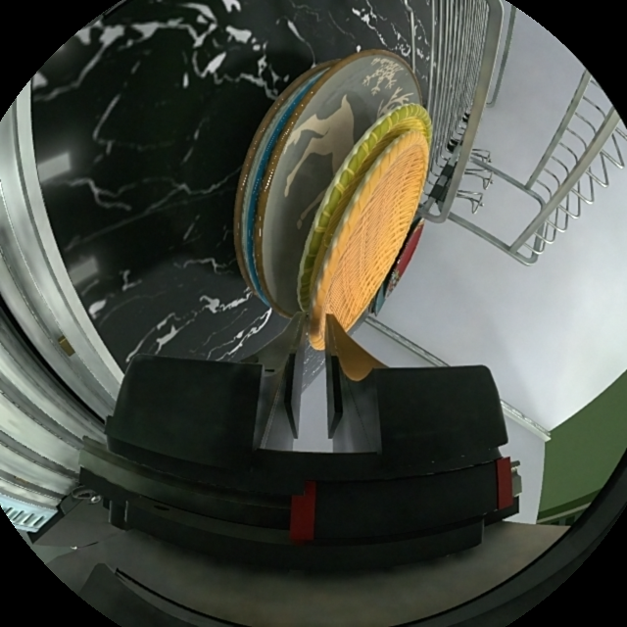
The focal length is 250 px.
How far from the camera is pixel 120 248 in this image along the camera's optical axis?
0.282 ft

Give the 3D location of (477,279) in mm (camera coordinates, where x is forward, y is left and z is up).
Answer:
(608, -463, 95)

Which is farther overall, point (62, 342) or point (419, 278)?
point (419, 278)

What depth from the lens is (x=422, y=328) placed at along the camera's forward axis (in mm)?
800

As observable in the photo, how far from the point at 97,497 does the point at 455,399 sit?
232mm

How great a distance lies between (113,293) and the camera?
0.093 m

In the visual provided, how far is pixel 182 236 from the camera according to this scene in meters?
0.114

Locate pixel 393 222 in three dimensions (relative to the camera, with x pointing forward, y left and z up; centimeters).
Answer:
(22.2, -7.6, 8.6)

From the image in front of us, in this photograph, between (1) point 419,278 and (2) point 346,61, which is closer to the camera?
(2) point 346,61

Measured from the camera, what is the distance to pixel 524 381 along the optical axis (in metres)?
0.634

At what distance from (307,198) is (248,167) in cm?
5.3

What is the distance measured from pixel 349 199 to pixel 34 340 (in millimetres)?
201

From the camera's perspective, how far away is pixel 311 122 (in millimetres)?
98

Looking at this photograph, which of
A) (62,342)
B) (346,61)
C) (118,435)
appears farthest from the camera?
(62,342)

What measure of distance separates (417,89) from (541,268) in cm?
62.7

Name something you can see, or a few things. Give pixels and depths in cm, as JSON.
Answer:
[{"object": "round plate", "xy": [364, 256], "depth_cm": 20.8}, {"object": "silver metal dish rack", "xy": [451, 171], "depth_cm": 31.2}]

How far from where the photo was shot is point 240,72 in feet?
0.253

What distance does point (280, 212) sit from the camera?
124mm
